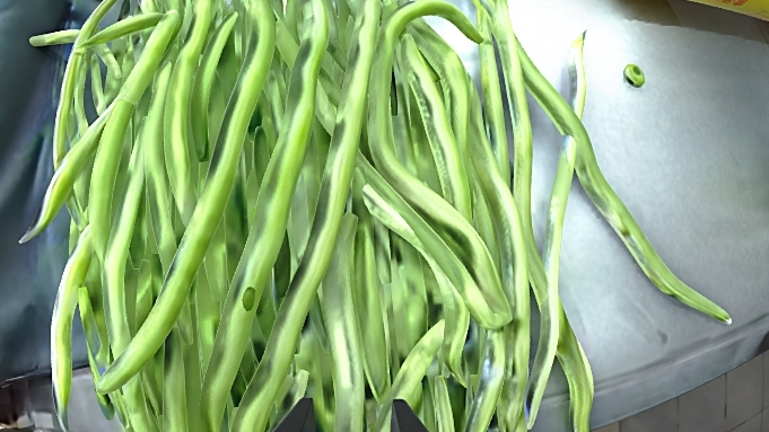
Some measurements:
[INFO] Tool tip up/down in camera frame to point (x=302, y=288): up
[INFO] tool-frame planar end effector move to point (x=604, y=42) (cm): right by 16, then up by 12
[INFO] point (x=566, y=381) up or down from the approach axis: down
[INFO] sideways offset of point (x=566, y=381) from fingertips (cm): right by 10
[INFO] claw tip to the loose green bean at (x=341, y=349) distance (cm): 3
